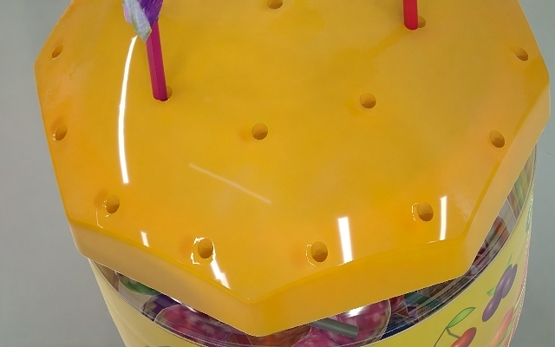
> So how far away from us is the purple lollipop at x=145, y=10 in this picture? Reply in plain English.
The purple lollipop at x=145, y=10 lies at roughly 32.3 centimeters from the camera.
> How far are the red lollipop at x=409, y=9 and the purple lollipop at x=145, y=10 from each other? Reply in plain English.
The Euclidean distance from the red lollipop at x=409, y=9 to the purple lollipop at x=145, y=10 measures 7.3 centimeters.
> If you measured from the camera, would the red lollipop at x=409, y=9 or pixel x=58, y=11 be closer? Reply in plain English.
In this photo, of the red lollipop at x=409, y=9 and pixel x=58, y=11, the one closer to the camera is the red lollipop at x=409, y=9.
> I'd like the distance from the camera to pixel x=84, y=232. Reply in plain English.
The z-distance from the camera to pixel x=84, y=232 is 36.4 centimeters.
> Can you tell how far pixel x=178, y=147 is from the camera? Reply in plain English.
The camera sees pixel x=178, y=147 at a depth of 34.8 centimeters.
